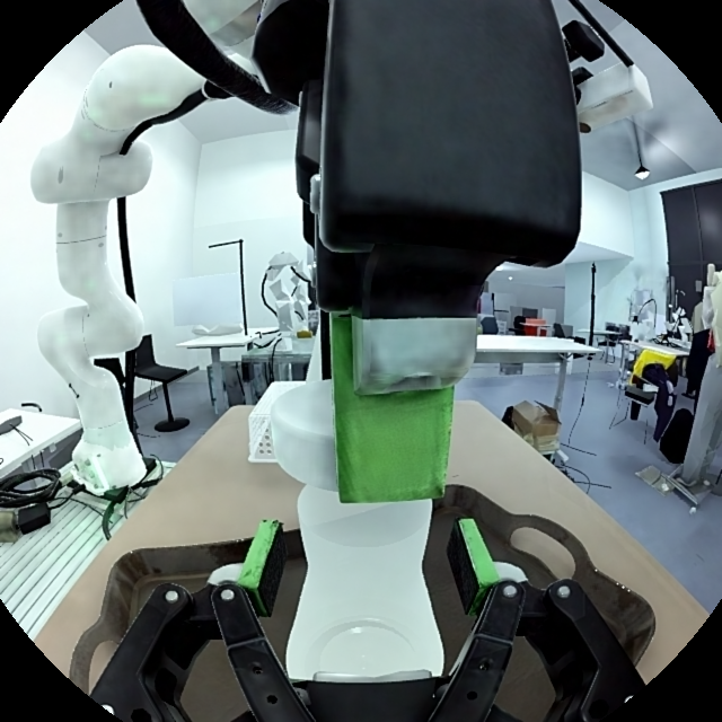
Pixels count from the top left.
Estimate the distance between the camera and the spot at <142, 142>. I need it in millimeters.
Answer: 293
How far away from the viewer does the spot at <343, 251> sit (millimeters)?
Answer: 25
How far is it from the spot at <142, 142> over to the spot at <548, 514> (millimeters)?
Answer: 787
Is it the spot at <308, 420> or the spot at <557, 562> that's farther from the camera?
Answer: spot at <557, 562>
